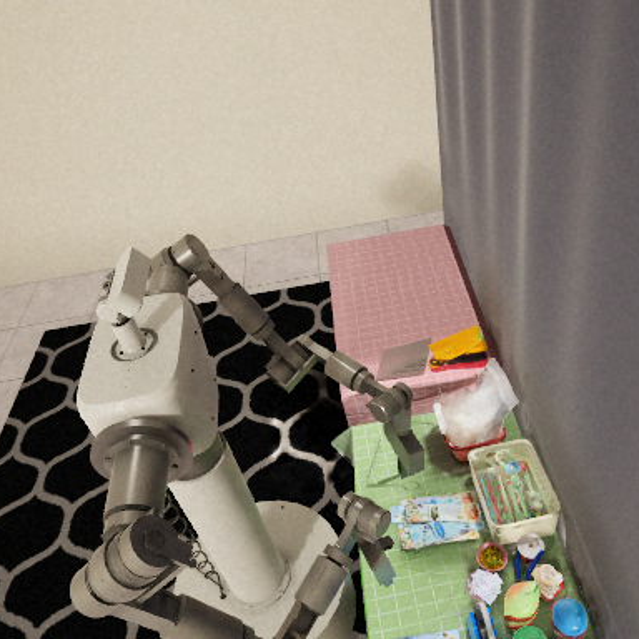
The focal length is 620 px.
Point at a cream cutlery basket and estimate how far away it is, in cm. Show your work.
Pixel: (515, 451)
Endpoints: (500, 442), (530, 533)
Size in the image = sqrt((530 - 500)^2 + (533 - 442)^2) = 96 px
Actual size: about 26.4 cm
Depth = focal length * actual size / size in the image = 620 * 26.4 / 96 = 170.5 cm
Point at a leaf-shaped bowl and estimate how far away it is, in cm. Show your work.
Pixel: (520, 604)
Endpoints: (504, 599), (539, 599)
Size in the image = 539 - 504 = 35 px
Actual size: about 8.3 cm
Depth = focal length * actual size / size in the image = 620 * 8.3 / 35 = 147.0 cm
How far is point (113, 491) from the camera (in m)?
1.02
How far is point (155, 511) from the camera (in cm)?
97.6
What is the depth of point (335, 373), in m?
1.61
